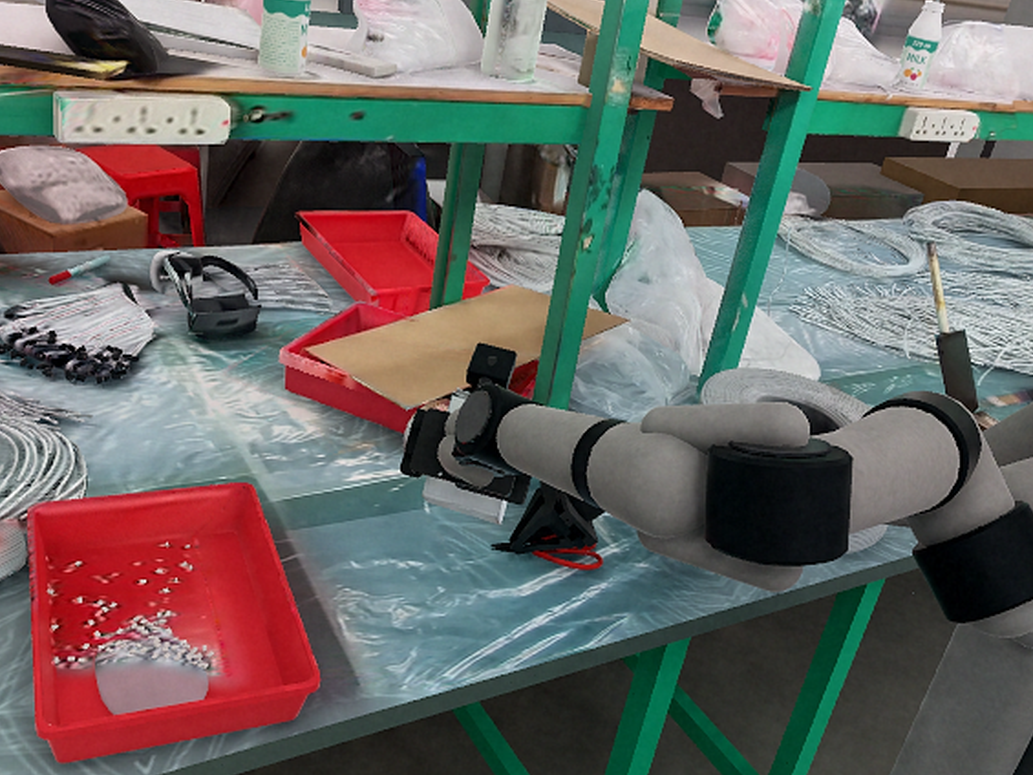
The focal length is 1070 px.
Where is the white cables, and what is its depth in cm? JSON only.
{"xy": [114, 335], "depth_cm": 164.9}
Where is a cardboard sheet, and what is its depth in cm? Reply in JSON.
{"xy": [655, 42], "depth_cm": 151.0}
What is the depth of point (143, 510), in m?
1.237
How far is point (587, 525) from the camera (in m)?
1.317
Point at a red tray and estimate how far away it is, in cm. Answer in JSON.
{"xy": [158, 576], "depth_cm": 119.6}
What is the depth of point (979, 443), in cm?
82.6
